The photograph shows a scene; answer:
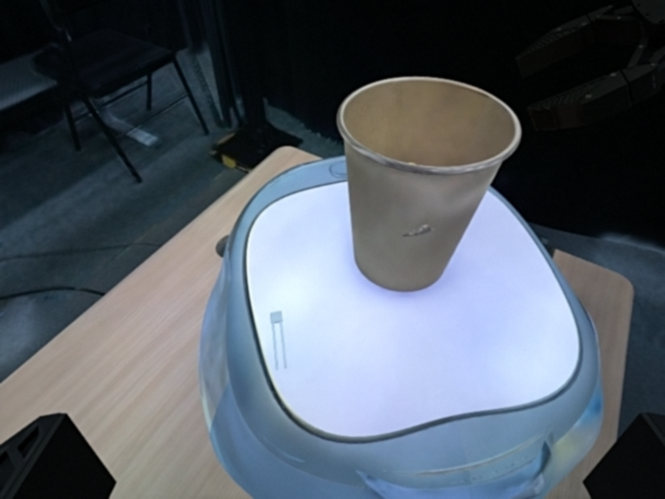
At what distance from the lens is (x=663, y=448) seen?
6.1 centimetres

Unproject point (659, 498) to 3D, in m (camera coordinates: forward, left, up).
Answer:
(0.062, -0.056, -0.042)

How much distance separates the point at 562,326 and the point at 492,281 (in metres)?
0.04

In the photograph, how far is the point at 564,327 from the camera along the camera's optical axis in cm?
17.9

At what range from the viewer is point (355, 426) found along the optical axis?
0.502 feet

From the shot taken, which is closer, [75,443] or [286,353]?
[75,443]

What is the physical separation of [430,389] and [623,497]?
0.311ft

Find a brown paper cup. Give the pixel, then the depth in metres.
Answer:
(386,128), 0.178 metres

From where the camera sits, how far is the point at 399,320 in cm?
18.1

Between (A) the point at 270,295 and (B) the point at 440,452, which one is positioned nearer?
(B) the point at 440,452

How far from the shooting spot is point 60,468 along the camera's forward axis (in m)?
0.06

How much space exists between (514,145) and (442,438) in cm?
11.8

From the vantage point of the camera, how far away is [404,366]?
0.17 meters

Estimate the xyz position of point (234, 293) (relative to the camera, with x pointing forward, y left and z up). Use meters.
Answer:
(0.198, 0.053, -0.024)

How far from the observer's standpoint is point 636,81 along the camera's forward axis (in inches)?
12.04

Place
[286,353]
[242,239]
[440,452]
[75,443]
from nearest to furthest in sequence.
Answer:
[75,443], [440,452], [286,353], [242,239]

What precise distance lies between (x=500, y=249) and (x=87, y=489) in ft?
0.67

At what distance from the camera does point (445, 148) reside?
0.590ft
